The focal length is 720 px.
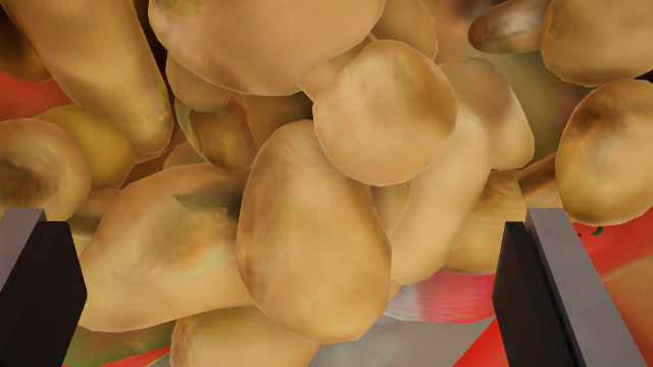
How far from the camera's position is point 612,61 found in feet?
0.58

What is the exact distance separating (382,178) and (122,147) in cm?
6.1

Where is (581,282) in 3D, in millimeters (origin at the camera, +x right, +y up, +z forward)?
(26, -10, 72)

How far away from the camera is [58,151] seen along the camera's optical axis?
14.0 cm

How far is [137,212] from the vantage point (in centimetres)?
14.7

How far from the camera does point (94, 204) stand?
151 mm

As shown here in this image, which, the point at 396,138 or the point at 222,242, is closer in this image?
the point at 396,138

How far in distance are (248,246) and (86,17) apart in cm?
5.5

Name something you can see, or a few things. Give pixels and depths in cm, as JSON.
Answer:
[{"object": "ginger root", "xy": [297, 264], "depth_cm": 13.8}]

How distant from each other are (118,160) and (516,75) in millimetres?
109

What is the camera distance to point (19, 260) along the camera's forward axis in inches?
2.96

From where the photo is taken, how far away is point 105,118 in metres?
0.16

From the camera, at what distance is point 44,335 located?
0.07 metres

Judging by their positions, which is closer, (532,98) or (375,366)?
(532,98)

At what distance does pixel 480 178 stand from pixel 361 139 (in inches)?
2.75

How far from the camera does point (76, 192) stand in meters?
0.14

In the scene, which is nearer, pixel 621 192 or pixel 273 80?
pixel 273 80

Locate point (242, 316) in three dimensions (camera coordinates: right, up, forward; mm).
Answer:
(-21, -33, 178)
